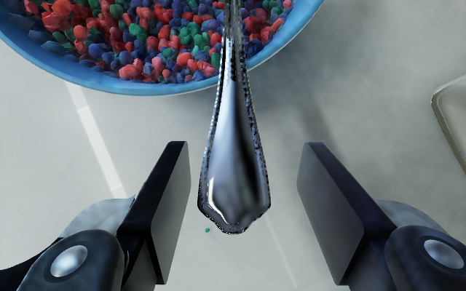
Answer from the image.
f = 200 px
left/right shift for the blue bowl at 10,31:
left by 10.2 cm
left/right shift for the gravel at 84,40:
left by 8.1 cm
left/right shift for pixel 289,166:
right by 3.7 cm
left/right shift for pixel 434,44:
right by 14.2 cm
